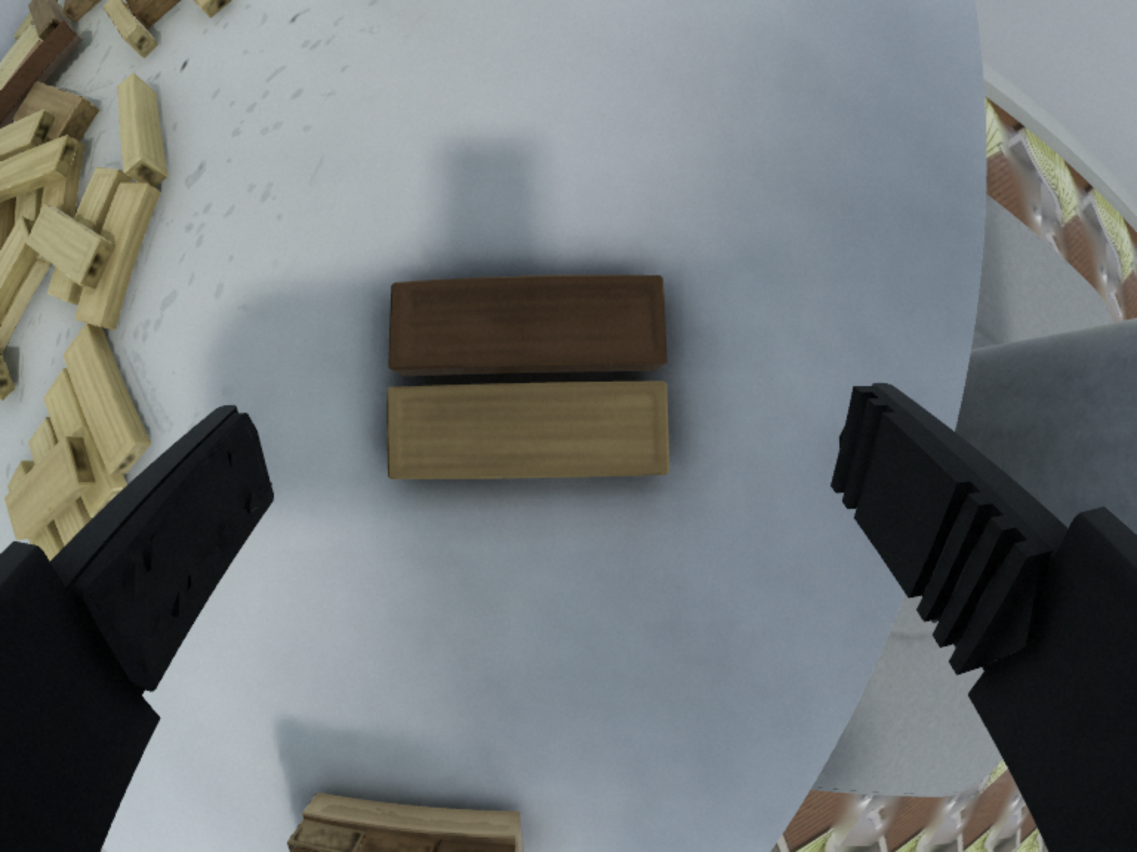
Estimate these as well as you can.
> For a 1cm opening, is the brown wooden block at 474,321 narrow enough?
no
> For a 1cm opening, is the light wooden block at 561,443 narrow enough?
no
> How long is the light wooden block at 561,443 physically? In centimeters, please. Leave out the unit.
6.6
